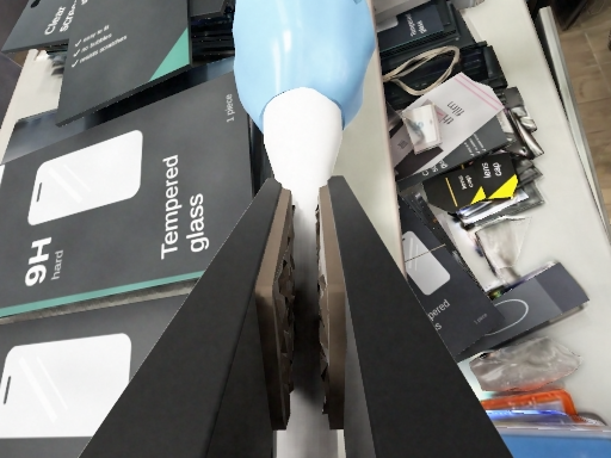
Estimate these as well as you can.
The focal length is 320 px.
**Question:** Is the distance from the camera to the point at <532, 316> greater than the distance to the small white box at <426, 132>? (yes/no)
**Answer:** No

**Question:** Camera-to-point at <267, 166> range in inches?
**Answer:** 5.7

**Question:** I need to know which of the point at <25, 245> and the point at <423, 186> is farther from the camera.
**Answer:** point at <423, 186>

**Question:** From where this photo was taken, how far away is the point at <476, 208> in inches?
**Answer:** 16.6

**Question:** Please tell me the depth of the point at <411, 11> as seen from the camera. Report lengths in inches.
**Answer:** 20.7

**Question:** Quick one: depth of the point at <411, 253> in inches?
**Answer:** 15.8

